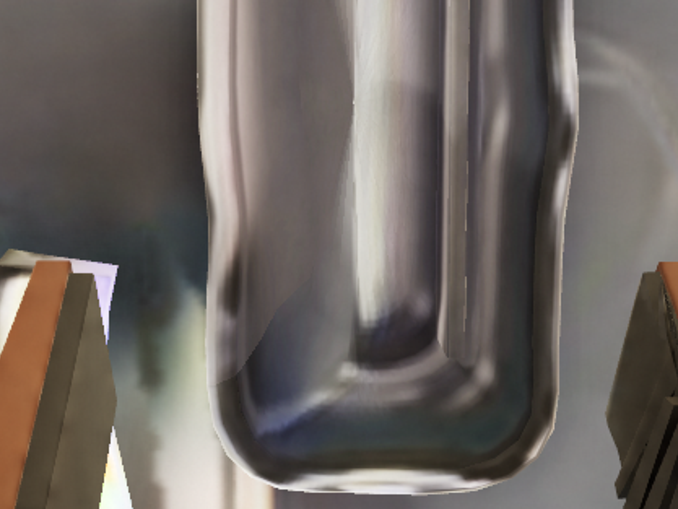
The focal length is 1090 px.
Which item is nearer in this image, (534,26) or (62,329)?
(62,329)

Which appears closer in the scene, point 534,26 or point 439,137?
point 534,26

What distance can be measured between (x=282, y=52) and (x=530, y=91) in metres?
0.041

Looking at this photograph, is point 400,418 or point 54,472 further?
point 400,418

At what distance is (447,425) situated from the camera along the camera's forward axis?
6.93 inches

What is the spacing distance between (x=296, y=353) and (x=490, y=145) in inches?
1.89

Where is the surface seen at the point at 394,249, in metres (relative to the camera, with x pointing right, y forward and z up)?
(0.009, 0.186, 0.001)

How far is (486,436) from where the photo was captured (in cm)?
17.3

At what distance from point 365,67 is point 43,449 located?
0.292ft

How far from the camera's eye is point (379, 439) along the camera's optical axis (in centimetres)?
17.3

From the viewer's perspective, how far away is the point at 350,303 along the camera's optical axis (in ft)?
0.618

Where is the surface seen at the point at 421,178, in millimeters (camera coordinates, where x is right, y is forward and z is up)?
(14, 182, 13)

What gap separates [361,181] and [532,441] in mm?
50

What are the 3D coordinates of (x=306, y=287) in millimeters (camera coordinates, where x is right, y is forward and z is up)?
(-6, 186, -6)

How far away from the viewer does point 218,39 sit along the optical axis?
15.1 centimetres

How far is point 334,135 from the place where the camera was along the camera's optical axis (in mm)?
180

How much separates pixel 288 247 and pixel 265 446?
0.111 feet

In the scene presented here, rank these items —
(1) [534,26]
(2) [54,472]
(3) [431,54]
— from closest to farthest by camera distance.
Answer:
(2) [54,472] → (1) [534,26] → (3) [431,54]

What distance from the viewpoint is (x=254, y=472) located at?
16.8 cm

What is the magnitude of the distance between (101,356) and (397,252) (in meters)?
0.064

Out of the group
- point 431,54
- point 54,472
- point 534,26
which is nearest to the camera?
point 54,472

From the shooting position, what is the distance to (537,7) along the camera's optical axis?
15.1 cm

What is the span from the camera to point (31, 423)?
0.115m
